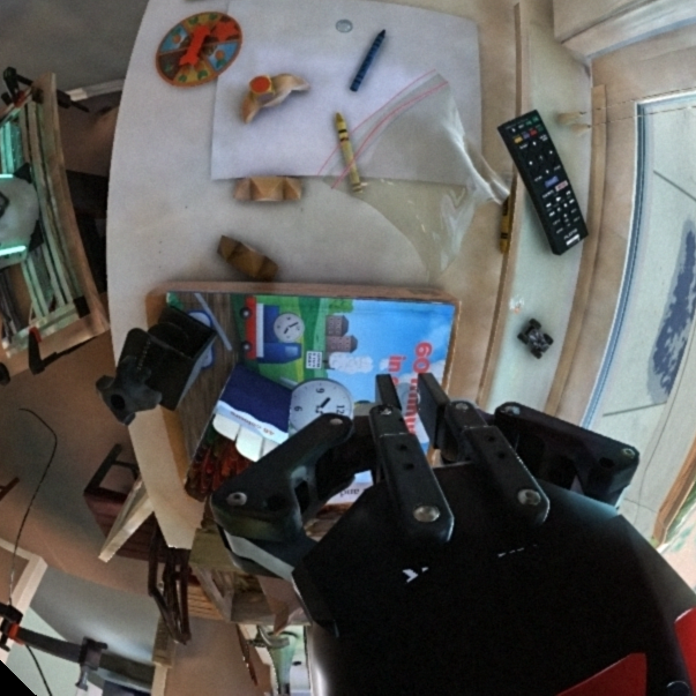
**Question:** Is the gripper pointing at the clear plastic bag at 439,195 tightly enough, meaning within 50 mm? True or false?
**Answer:** false

**Question:** For alignment with the black clamp at 180,356, would you move the gripper left or right?
**Answer:** left

**Question:** Distance of the black remote at 532,166 from the gripper fingertips? Give it in mm. Leave out the unit.
**Answer:** 221

**Question:** How far apart are the fingertips and the round spinner? Give it in mm. Leave out the unit.
**Answer:** 389

**Question:** Suppose you drive the end effector forward by 110 mm. Would you still come up short of the black clamp at 180,356? True or false?
**Answer:** false

